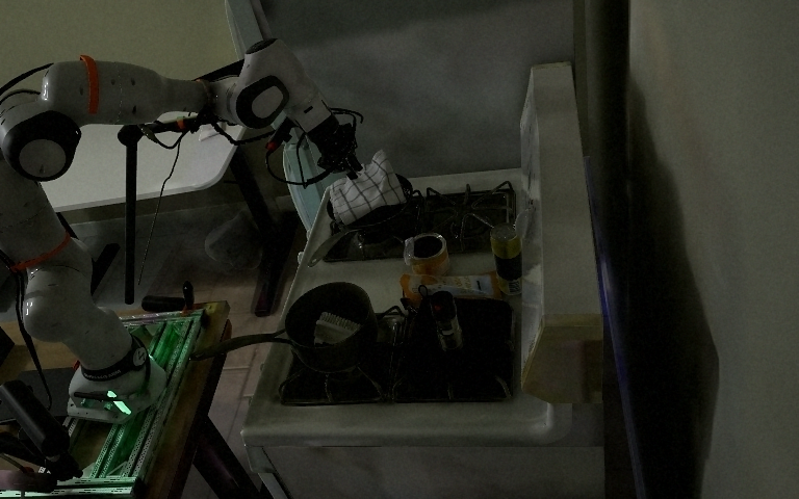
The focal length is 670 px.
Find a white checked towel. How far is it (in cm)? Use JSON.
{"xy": [383, 190], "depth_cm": 148.9}
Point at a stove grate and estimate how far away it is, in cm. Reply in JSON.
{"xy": [513, 199], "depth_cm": 156.3}
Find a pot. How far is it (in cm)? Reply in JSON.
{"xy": [361, 311], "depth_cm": 131.6}
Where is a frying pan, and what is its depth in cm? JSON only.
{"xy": [374, 228], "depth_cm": 148.8}
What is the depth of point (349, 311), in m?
1.330
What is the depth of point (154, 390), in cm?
149.4
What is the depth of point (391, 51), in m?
1.513
